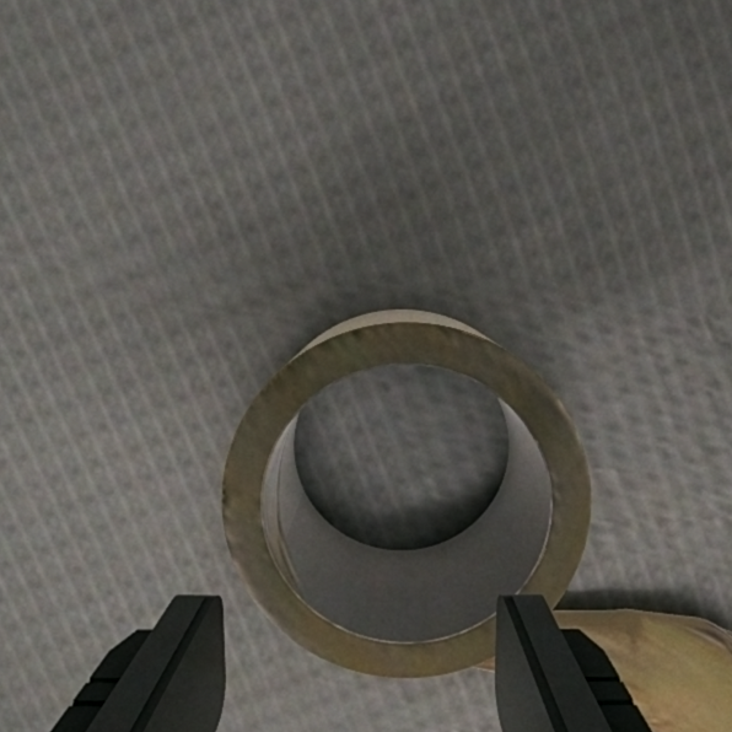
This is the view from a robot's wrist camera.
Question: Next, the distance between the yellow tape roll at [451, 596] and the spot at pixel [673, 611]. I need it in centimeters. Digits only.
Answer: 9.6

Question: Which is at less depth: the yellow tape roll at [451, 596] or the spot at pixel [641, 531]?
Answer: yellow tape roll at [451, 596]

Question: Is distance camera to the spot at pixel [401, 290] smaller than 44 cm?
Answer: Yes.

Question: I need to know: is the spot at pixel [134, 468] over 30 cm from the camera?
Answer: No.

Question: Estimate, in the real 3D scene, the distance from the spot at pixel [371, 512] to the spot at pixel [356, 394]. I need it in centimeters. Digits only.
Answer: 4.4

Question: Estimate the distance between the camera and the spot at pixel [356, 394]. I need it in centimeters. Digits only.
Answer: 20.0

